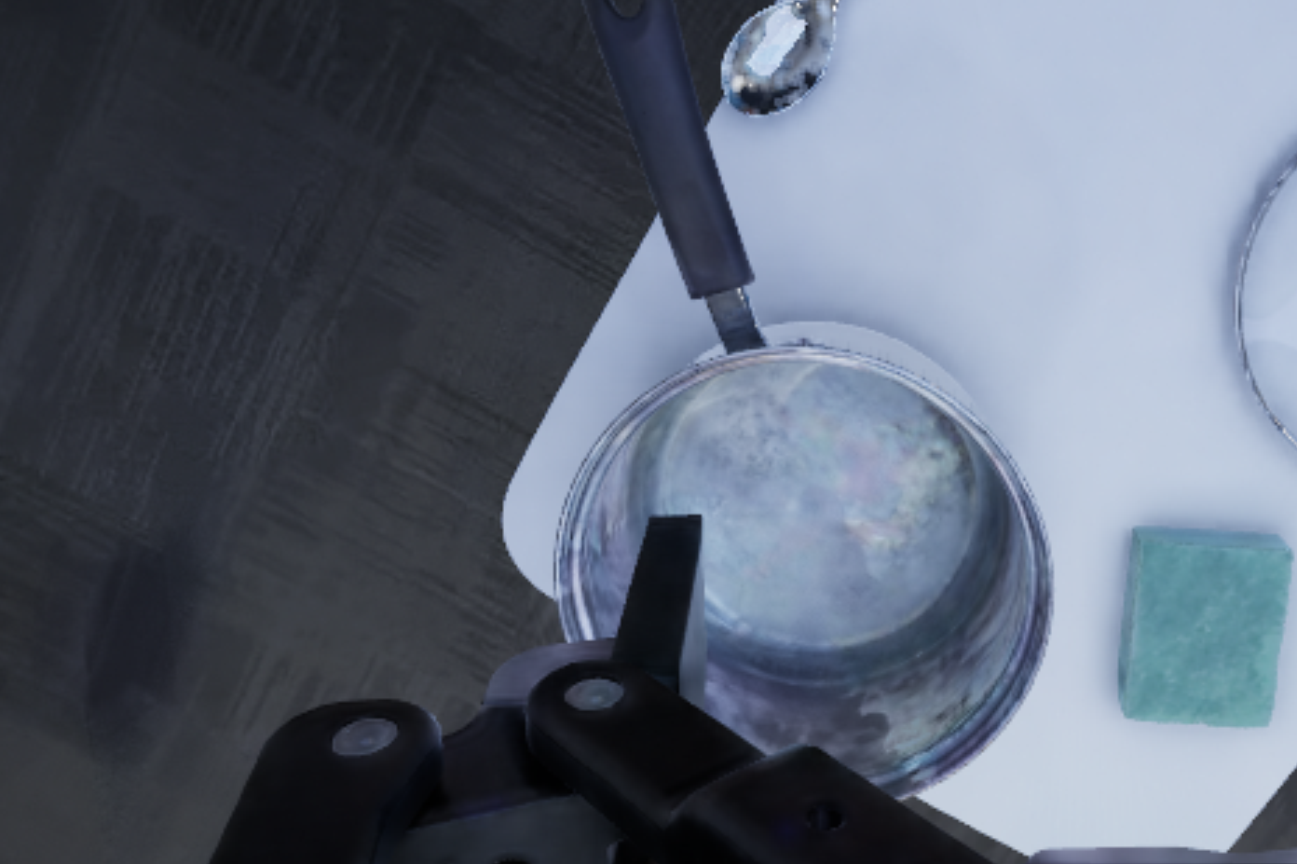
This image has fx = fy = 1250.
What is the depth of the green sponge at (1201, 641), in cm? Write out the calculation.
Actual size ≈ 8.3 cm
Edges: (1193, 723), (1213, 529)
Size in pixels = √((1213 − 1193)² + (723 − 529)²) = 195 px
Depth = focal length × actual size ÷ size in pixels = 1250 × 8.3 ÷ 195 = 53.2 cm
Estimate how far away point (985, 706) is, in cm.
45.1
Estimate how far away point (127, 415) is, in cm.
123.2
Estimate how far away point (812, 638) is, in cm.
54.5
